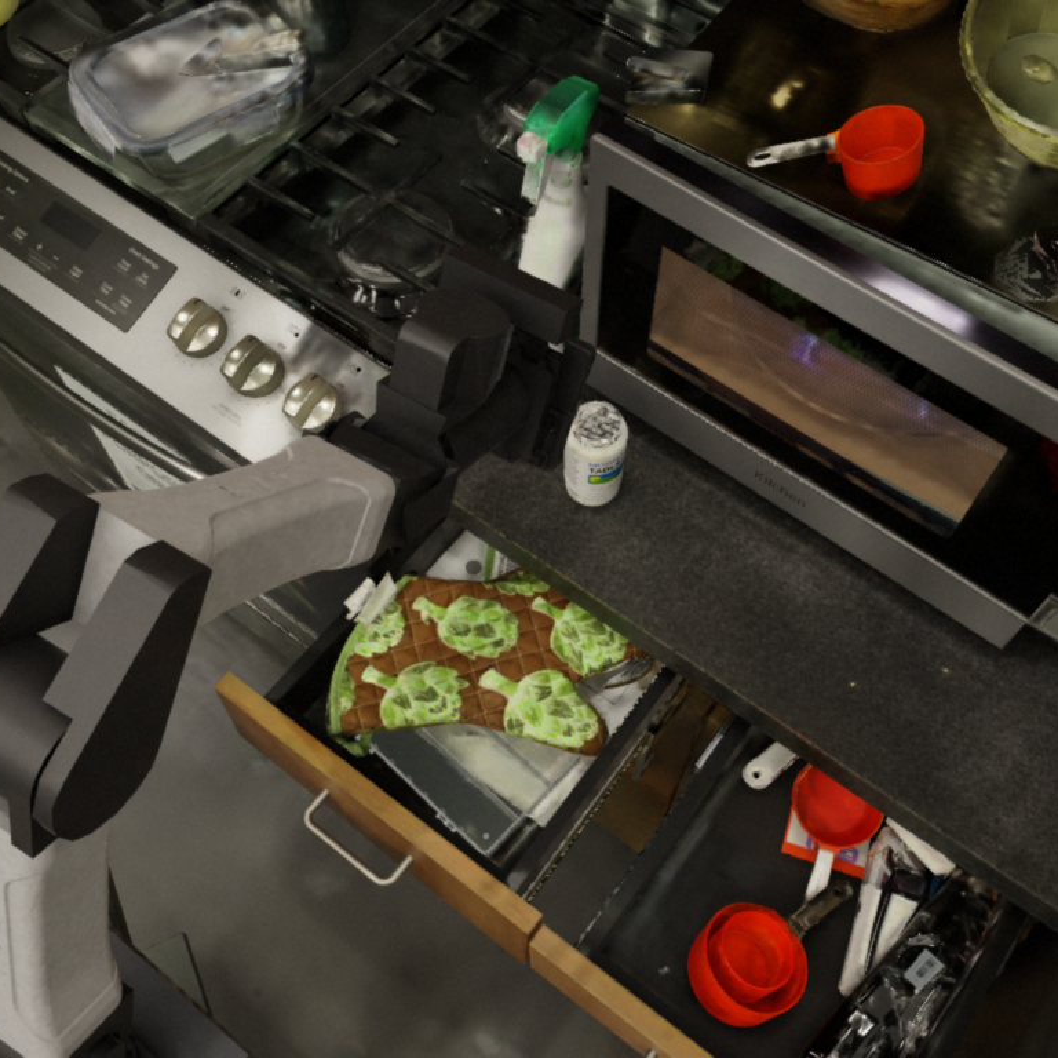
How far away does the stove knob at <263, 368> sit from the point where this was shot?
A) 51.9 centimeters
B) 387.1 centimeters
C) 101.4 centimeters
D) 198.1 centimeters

C)

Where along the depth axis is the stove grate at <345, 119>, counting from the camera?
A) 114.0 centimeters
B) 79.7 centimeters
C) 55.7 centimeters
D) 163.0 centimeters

A)

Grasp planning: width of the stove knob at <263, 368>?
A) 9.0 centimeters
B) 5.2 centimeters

B)

